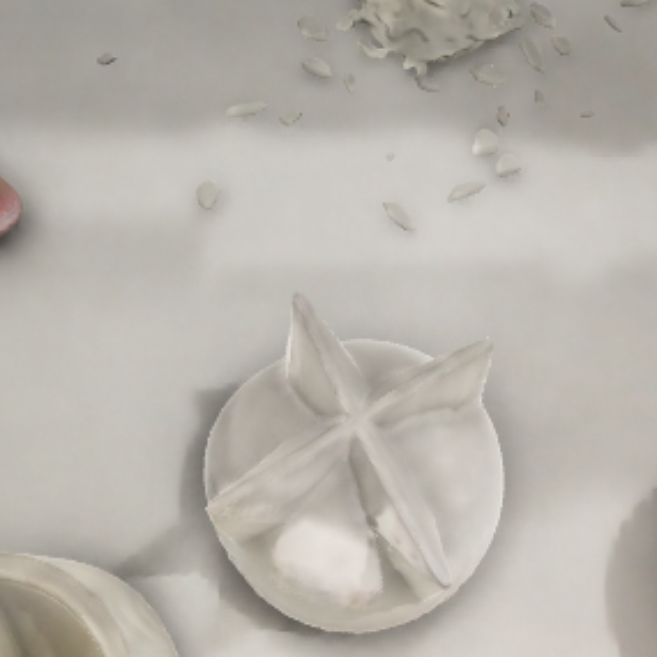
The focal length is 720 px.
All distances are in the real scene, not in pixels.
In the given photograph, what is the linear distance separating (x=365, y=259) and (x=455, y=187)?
0.04 meters

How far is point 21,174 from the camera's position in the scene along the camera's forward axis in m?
0.26

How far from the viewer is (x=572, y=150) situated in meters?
0.26

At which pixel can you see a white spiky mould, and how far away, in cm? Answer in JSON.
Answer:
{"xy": [353, 429], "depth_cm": 16.3}

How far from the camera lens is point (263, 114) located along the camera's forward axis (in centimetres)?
26.8

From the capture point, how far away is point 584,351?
0.750 feet

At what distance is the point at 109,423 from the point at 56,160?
0.10m

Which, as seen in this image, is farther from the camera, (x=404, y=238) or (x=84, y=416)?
(x=404, y=238)

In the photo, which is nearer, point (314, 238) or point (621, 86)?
point (314, 238)

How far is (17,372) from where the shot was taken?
0.746ft

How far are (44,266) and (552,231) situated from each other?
171mm

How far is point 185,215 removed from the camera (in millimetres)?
251

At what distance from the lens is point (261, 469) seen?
0.16 meters

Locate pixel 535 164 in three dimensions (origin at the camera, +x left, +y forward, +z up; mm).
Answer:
(-74, 258, 58)

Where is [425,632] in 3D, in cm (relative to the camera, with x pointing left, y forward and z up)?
(-2.7, 19.4, -8.5)

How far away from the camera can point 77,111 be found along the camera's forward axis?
26.9cm

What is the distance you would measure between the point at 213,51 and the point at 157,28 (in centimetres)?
2.4

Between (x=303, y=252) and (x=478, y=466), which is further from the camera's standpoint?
(x=303, y=252)
